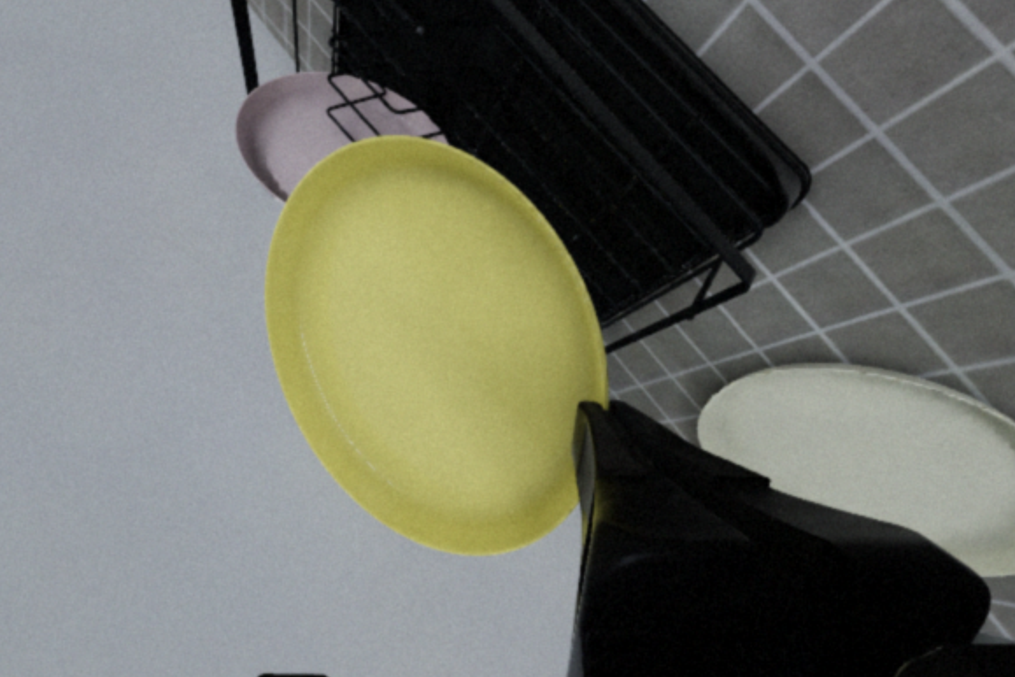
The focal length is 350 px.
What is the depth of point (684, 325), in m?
0.301
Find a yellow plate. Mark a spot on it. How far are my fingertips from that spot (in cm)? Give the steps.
Where the fingertips would meet: pixel (594, 428), depth ≈ 12.0 cm
Yellow plate: pixel (440, 414), depth ≈ 17.0 cm
Ahead = object depth - fingertip depth = 17.0 - 12.0 = 5.0 cm
Right of the fingertips ≈ -5.7 cm
Down from the fingertips ≈ 0.8 cm
Total distance = √(ahead² + right² + down²) = √(5.0² + (-5.7)² + 0.8²) = 7.6 cm
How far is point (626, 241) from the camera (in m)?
0.284
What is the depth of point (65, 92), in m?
0.354
